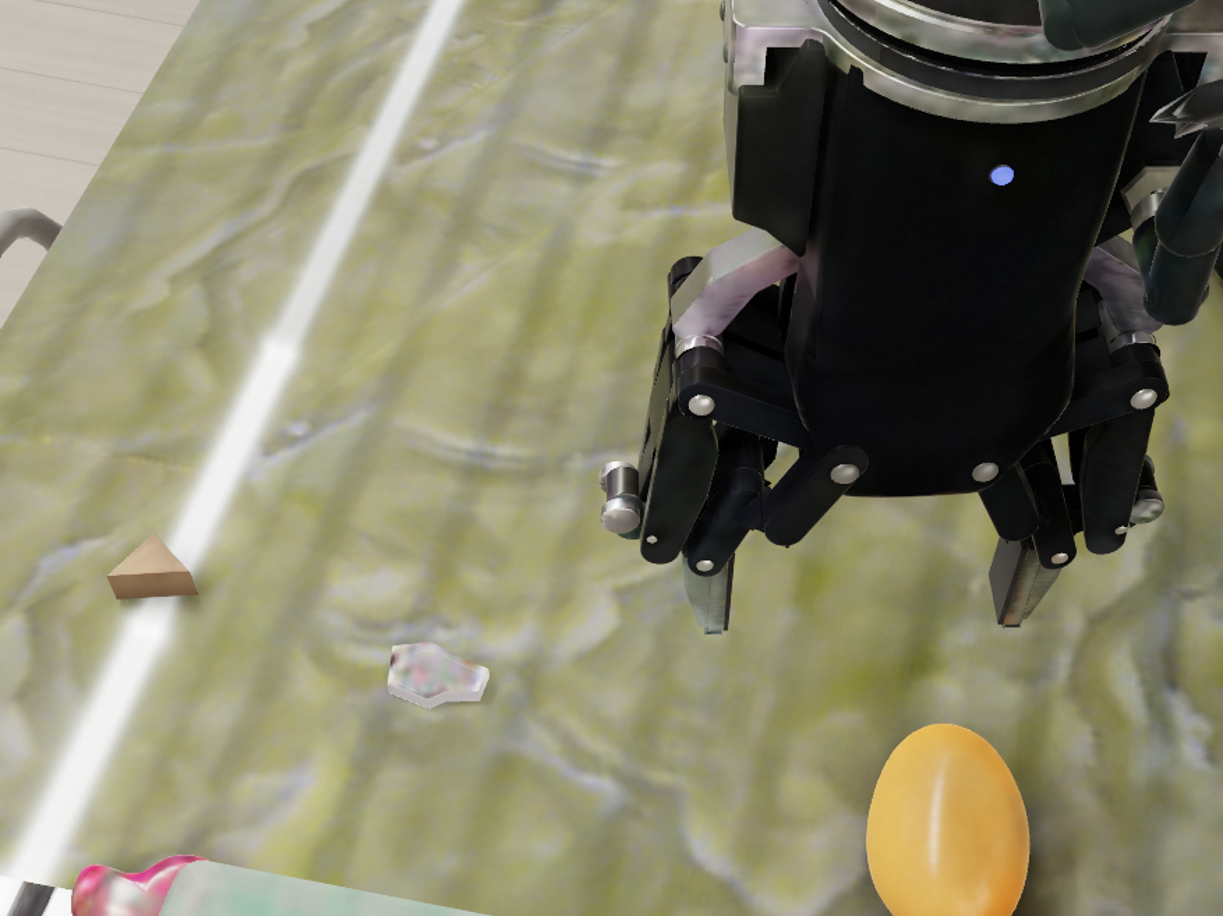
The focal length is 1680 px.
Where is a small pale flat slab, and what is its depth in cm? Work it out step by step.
Position in the image: (423, 668)
Edges: (390, 659), (480, 695)
Size in pixels = sqrt((480 - 390)^2 + (695 - 659)^2) = 97 px
Real size: about 3.1 cm
Depth = focal length * real size / size in pixels = 1680 * 3.1 / 97 = 53.7 cm
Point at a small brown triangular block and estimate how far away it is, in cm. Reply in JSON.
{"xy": [149, 559], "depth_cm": 54.4}
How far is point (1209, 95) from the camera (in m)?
0.223
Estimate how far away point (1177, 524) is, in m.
0.591
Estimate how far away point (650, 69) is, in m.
0.712
